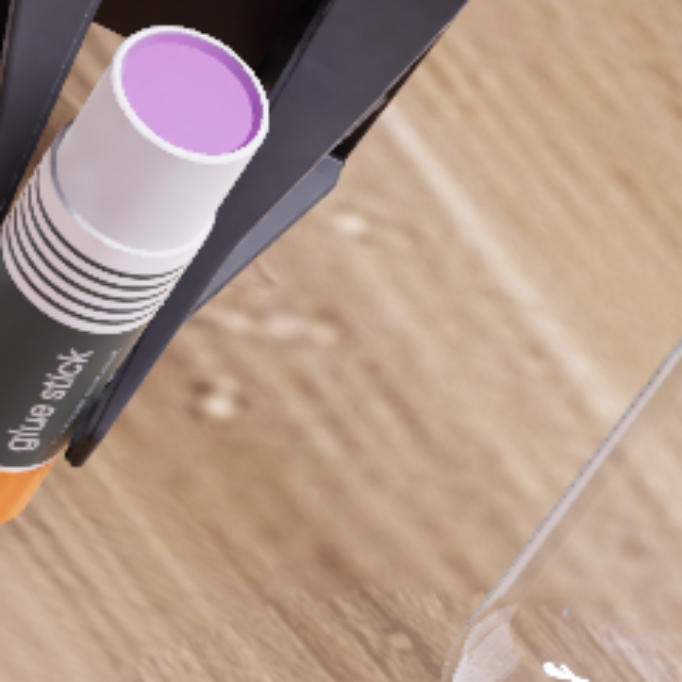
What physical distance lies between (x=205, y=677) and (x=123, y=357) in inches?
2.87

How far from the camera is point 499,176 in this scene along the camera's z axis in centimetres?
86.2

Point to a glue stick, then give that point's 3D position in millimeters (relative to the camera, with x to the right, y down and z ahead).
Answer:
(103,241), at (-35, -15, 681)

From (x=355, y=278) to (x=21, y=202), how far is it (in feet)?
0.477

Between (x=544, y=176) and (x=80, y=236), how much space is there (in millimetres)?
201

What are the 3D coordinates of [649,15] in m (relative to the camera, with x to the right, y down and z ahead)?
(0.060, -0.063, 0.907)

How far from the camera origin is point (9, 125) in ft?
2.312

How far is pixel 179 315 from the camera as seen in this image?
2.339 feet

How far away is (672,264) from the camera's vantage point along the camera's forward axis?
866 millimetres

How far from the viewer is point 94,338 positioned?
698 millimetres

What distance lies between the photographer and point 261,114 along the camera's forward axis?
0.678 m

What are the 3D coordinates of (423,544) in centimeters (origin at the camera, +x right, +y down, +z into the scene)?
(1.4, 3.5, 79.7)

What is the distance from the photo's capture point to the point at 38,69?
70.3 centimetres

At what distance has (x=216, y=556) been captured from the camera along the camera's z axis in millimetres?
777

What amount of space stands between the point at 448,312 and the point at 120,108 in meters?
0.177
